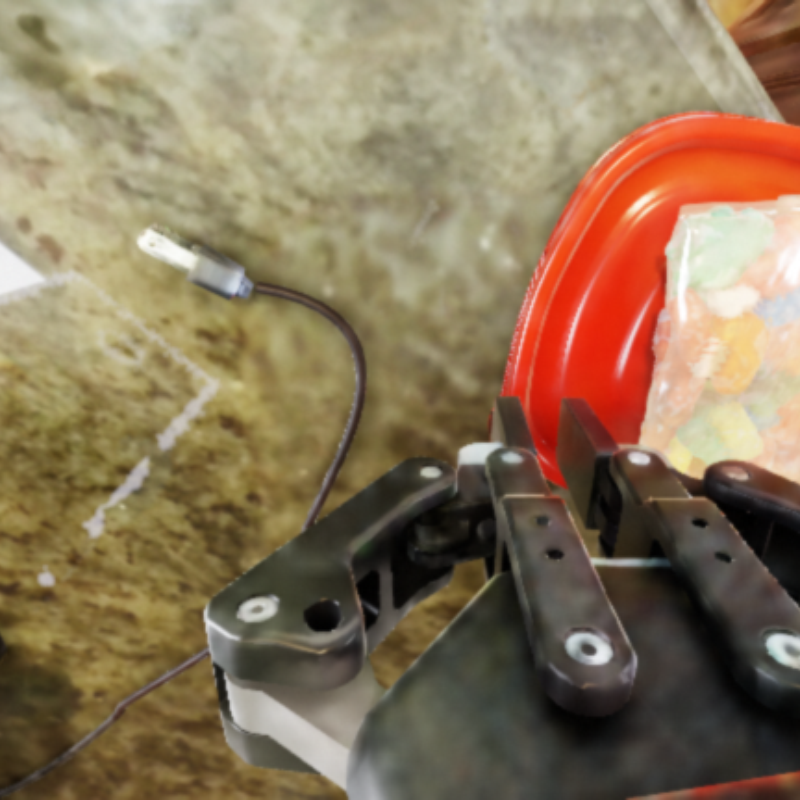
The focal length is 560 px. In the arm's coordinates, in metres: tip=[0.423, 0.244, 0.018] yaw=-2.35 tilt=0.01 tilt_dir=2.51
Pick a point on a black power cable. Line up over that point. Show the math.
Black power cable: pixel (219, 278)
Going straight down, the gripper lands at: (508, 359)
Error right in the picture ≈ -0.109 m
Error up in the picture ≈ 0.034 m
Picture right, in the arm's axes = (cos(yaw), sin(yaw)) = (cos(-2.35), sin(-2.35)) = (-0.703, -0.711)
Picture up, in the arm's axes = (-sin(yaw), cos(yaw)) = (0.711, -0.703)
Move = error right · picture right + error up · picture up = -0.109 · (-0.703, -0.711) + 0.034 · (0.711, -0.703) = (0.101, 0.054) m
Goal = tip + move = (0.423, 0.244) + (0.101, 0.054) = (0.524, 0.298) m
Length of the move = √(0.101² + 0.054²) = 0.115 m
Already lined up (within 0.02 m)? 0.115 ≥ 0.02, so no
